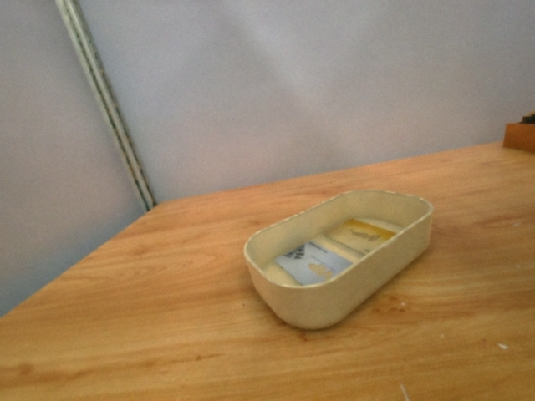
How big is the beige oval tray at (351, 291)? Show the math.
Real size ≈ 16.4 cm
Opposite edges: (259, 293), (431, 216)
Size in pixels = sqrt((431 - 259)^2 + (293 - 216)^2) = 188 px
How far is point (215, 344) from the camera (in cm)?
15.9
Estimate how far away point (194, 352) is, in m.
0.157
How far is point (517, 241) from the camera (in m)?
0.200
